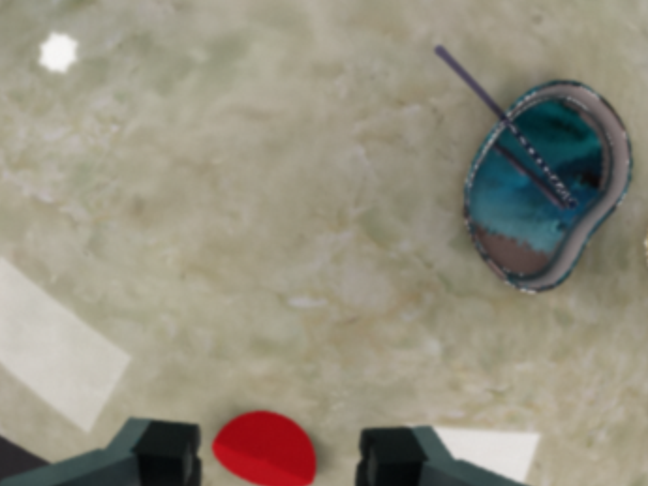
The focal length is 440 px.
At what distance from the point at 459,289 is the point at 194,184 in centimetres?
22.1

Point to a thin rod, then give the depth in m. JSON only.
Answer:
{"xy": [541, 166], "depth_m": 0.324}

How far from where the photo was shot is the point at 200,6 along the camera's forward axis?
327 millimetres

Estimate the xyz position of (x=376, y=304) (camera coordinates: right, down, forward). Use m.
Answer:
(0.040, 0.047, 0.334)

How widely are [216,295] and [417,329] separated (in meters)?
0.157

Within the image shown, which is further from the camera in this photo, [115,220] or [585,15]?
[585,15]

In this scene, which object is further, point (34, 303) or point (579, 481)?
point (579, 481)

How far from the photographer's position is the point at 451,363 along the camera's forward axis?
338 mm

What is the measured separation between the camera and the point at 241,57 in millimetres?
329

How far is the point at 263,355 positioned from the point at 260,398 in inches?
1.40

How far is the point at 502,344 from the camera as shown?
341 millimetres

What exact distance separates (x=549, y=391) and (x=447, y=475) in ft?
1.133

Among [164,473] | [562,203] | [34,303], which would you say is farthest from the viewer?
[562,203]

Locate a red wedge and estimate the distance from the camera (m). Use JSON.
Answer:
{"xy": [267, 436], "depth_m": 0.316}

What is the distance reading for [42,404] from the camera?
31.4cm

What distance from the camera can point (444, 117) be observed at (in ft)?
1.113

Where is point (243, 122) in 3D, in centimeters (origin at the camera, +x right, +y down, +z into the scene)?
(-6.0, -9.3, 32.8)

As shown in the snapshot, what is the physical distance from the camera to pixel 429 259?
1.107ft

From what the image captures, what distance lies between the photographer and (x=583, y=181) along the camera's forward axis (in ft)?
1.133
